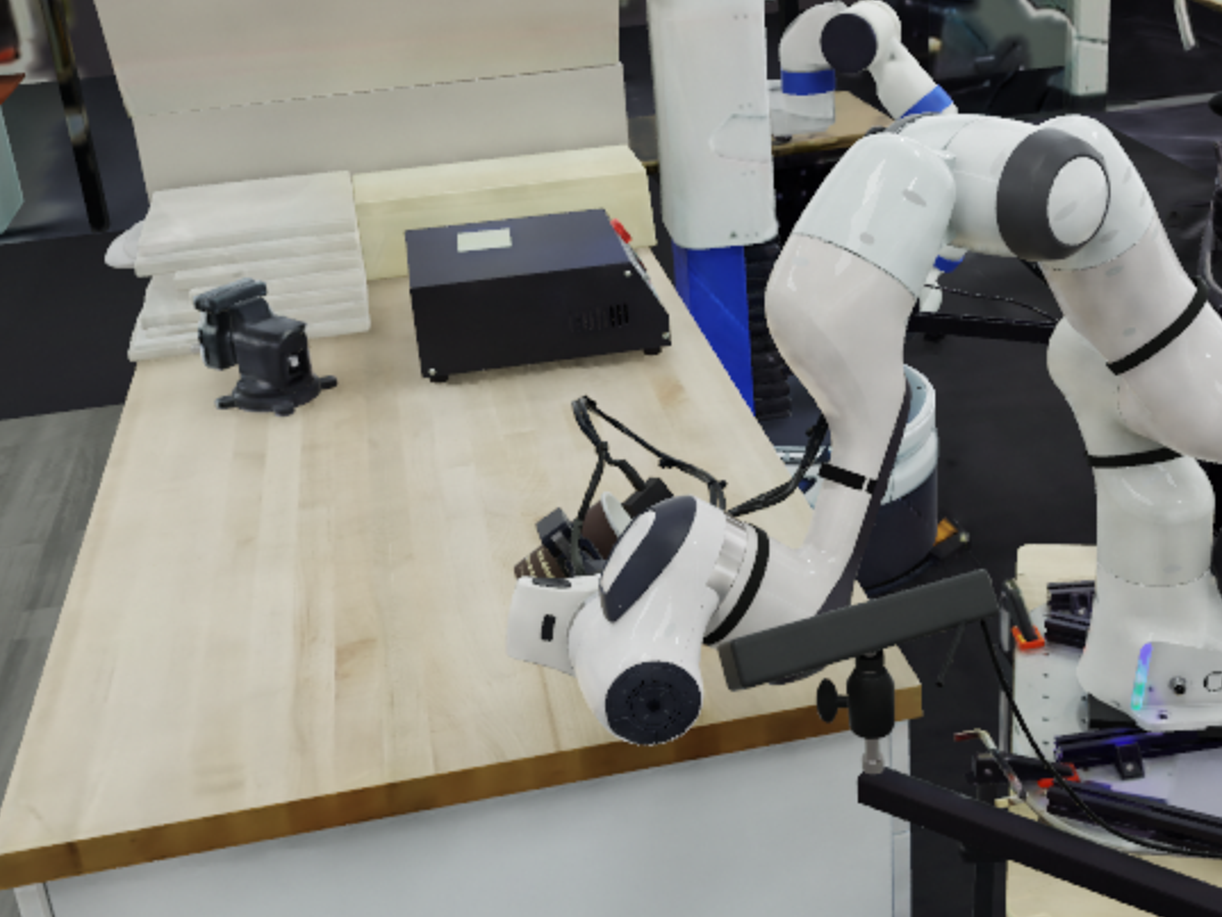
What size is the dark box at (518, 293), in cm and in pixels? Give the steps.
Actual span ≈ 33.3 cm
Edges: (412, 308), (650, 276)
Span in the image = √((650 - 412)² + (308 - 276)²) = 240 px
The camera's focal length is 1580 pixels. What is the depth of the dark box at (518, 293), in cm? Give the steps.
Distance = focal length × actual span / span in the image = 1580 × 33.3 / 240 = 219.2 cm
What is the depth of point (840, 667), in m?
1.499
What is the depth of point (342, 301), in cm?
240.8
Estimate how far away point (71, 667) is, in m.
1.570
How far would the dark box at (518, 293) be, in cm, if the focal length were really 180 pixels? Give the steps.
Distance = focal length × actual span / span in the image = 180 × 33.3 / 240 = 25.0 cm
